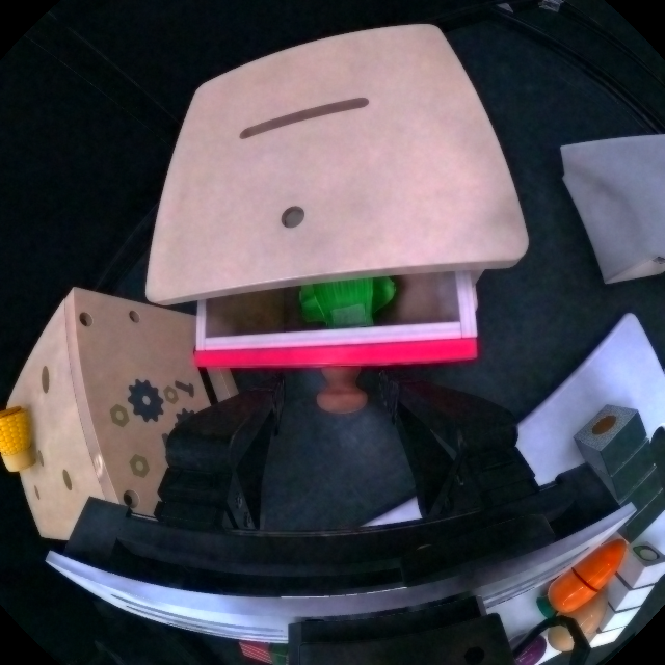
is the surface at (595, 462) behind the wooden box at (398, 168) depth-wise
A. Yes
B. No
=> A.
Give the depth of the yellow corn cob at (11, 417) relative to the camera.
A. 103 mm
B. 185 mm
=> A.
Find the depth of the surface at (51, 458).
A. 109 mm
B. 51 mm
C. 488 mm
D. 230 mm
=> A.
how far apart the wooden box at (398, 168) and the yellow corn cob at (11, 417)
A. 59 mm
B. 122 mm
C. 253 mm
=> C.
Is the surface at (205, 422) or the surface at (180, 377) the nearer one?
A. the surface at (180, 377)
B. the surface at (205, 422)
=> B.
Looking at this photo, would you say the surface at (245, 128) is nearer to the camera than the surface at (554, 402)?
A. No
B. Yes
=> B.
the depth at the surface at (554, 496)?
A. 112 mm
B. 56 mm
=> B.
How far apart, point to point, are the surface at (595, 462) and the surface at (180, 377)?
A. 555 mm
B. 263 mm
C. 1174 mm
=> B.
